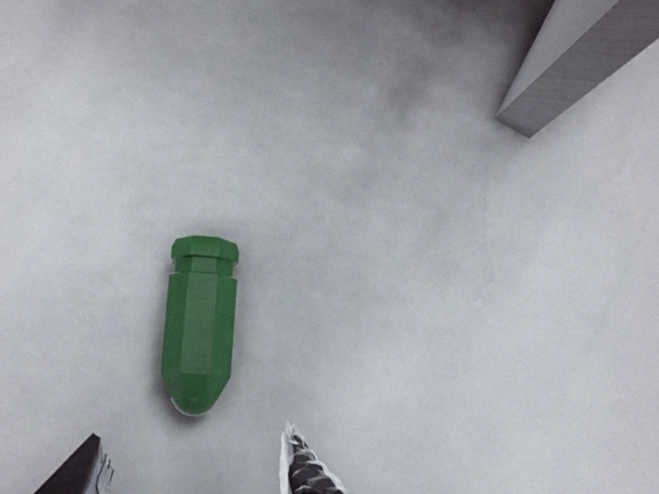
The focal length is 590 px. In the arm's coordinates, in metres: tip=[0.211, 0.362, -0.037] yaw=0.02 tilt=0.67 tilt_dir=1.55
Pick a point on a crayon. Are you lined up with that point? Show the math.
Crayon: at (195, 361)
Going straight down, the gripper lands at: (201, 440)
Offset right in the image: about -0.002 m
Offset up in the image: about 0.020 m
Image right, in the arm's axes = (cos(yaw), sin(yaw)) = (cos(0.02), sin(0.02)) = (1.000, 0.020)
Image up, in the arm's axes = (-sin(yaw), cos(yaw)) = (-0.020, 1.000)
Move = offset right * image right + offset up * image up = -0.002 * (1.000, 0.020) + 0.020 * (-0.020, 1.000) = (-0.002, 0.020) m
New position = tip + move = (0.211, 0.362) + (-0.002, 0.020) = (0.209, 0.382) m
Length of the move = sqrt((-0.002)^2 + 0.020^2) = 0.02010 m
Lined up (within 0.02 m)? 0.02010 >= 0.02, so no
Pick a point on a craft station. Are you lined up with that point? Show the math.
Craft station: at (585, 16)
Going straight down, the gripper lands at: (201, 440)
Offset right in the image: about 0.089 m
Offset up in the image: about 0.099 m
Image right, in the arm's axes = (cos(yaw), sin(yaw)) = (cos(0.02), sin(0.02)) = (1.000, 0.020)
Image up, in the arm's axes = (-sin(yaw), cos(yaw)) = (-0.020, 1.000)
Move = offset right * image right + offset up * image up = 0.089 * (1.000, 0.020) + 0.099 * (-0.020, 1.000) = (0.087, 0.101) m
New position = tip + move = (0.211, 0.362) + (0.087, 0.101) = (0.298, 0.463) m
Length of the move = sqrt(0.087^2 + 0.101^2) = 0.133 m
Lined up (within 0.02 m)? 0.133 >= 0.02, so no
